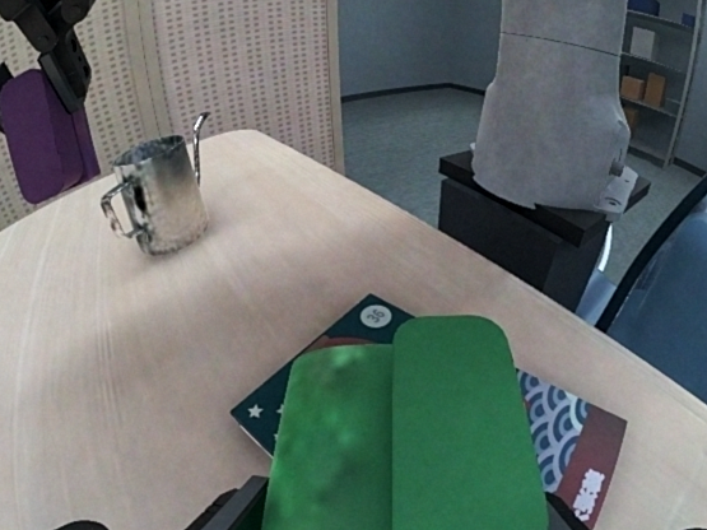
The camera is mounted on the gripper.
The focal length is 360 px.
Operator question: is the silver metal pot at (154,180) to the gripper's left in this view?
Yes.
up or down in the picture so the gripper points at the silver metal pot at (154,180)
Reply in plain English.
Shift up.
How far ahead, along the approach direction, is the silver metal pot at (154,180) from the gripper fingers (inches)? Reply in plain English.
4.5 inches in the pointing direction.
